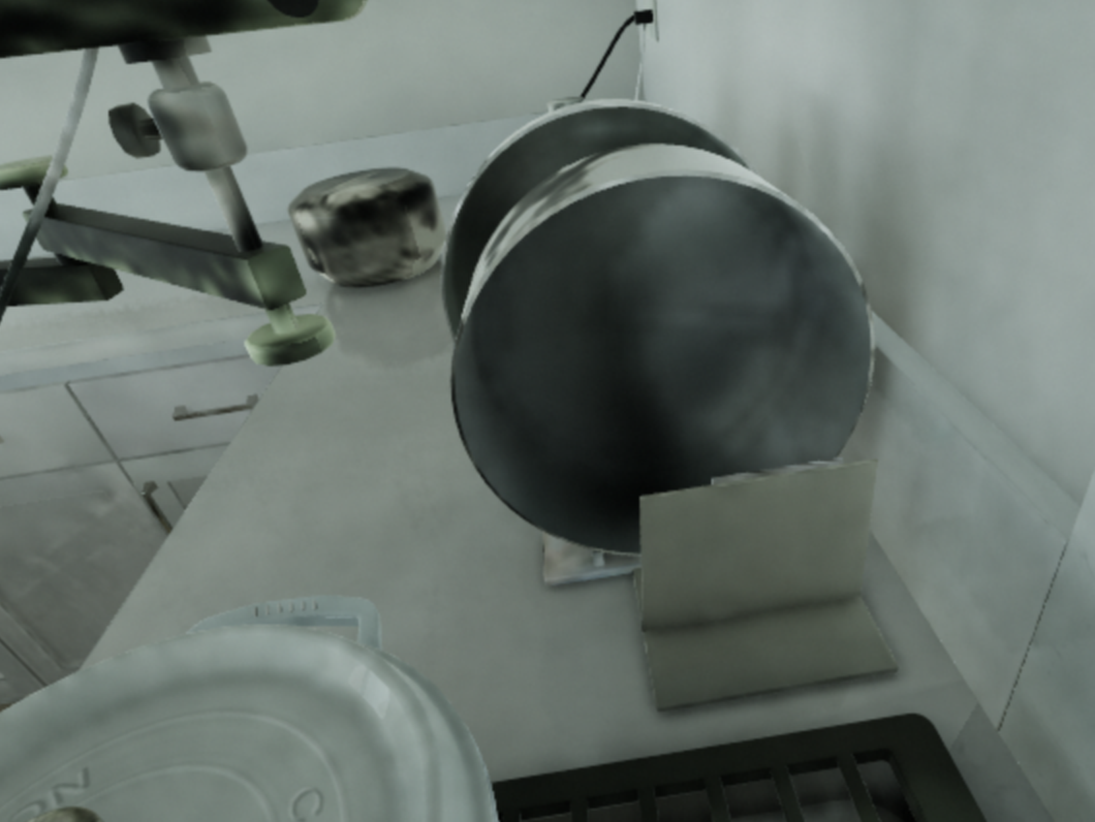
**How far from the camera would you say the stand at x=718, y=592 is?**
18.6 inches.

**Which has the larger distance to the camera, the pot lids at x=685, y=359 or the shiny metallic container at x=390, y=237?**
The shiny metallic container.

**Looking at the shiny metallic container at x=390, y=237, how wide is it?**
9.4 inches.

